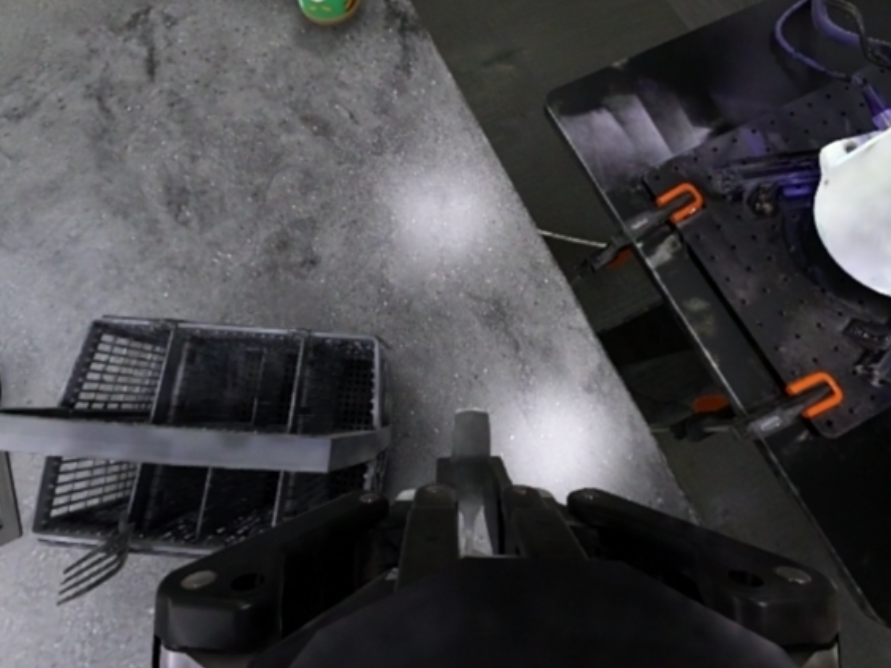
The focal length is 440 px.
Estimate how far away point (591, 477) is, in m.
0.41
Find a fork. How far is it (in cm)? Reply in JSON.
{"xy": [127, 532], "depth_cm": 26.5}
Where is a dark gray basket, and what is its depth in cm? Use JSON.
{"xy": [185, 448], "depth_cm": 21.0}
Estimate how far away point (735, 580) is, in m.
0.09
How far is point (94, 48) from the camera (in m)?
0.54
